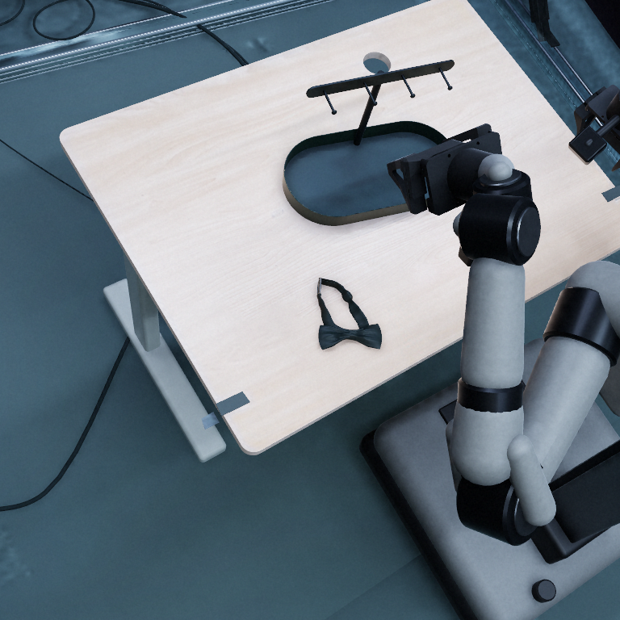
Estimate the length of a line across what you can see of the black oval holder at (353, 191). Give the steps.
Physical span: about 27.4 cm
Opposite edges: (285, 159), (443, 135)
Apparent span = sqrt((443 - 285)^2 + (159 - 135)^2) = 160 px
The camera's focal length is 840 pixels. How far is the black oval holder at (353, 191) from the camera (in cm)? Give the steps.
Depth = focal length * physical span / apparent span = 840 * 27.4 / 160 = 143.8 cm
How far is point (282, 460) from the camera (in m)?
1.810
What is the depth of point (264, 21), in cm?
230.5
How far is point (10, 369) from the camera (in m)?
1.761
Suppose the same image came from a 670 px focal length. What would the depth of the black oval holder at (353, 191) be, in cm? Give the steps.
Depth = focal length * physical span / apparent span = 670 * 27.4 / 160 = 114.7 cm
